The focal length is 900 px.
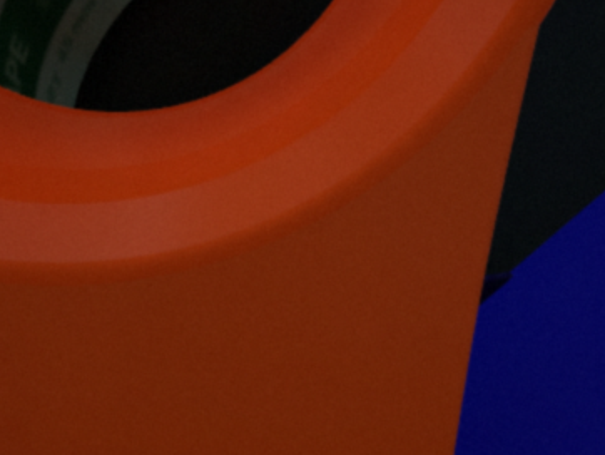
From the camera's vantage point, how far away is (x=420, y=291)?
0.070 meters

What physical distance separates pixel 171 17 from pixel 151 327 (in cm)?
12.9

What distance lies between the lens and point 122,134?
94mm

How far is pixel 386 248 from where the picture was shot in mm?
69

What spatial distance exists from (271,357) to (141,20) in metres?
0.131

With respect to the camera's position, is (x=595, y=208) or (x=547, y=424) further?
(x=595, y=208)

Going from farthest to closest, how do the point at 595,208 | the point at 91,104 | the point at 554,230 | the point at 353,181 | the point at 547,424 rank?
the point at 554,230, the point at 91,104, the point at 595,208, the point at 547,424, the point at 353,181

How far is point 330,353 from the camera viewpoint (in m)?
0.070

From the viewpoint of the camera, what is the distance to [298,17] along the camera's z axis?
19.0 cm

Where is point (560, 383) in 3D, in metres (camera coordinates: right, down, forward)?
(0.029, 0.017, 0.101)

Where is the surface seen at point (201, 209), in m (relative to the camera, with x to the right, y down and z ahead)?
(-0.008, -0.001, 0.069)

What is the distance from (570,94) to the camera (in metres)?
0.205

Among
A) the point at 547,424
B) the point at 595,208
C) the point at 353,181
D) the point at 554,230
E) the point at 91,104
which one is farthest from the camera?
the point at 554,230

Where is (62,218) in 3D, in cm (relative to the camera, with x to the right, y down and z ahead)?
(-1.8, -0.1, 6.8)

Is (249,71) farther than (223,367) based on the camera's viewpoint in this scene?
Yes

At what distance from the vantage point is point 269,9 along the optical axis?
7.43 inches

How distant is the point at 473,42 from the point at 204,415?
3.5 centimetres

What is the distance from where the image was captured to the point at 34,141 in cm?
8.6

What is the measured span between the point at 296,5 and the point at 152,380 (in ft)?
0.439

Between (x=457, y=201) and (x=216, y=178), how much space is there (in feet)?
0.061

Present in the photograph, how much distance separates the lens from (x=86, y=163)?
7.9 cm

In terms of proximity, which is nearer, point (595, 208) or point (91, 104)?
point (595, 208)

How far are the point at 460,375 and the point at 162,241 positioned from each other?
0.085 ft
